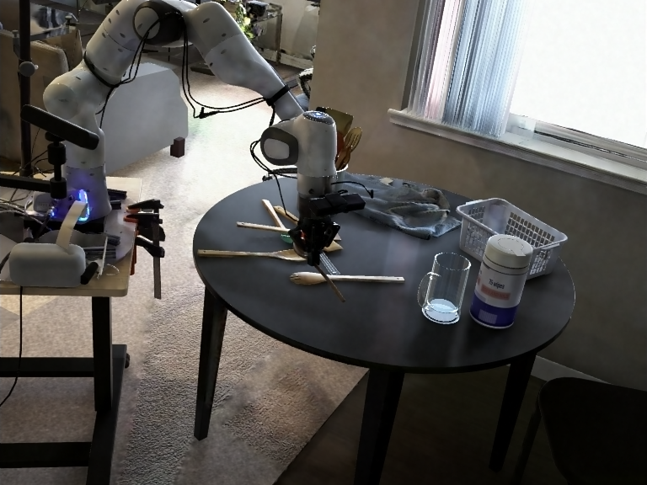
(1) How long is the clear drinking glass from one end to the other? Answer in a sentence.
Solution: The maximum extent of the clear drinking glass is roughly 0.6ft.
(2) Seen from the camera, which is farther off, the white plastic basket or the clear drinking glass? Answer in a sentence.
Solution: Comparing the white plastic basket with the clear drinking glass, the object at greater depth is the white plastic basket.
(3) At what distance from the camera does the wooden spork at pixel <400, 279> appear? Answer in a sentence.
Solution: The wooden spork at pixel <400, 279> sits 6.8ft from the camera.
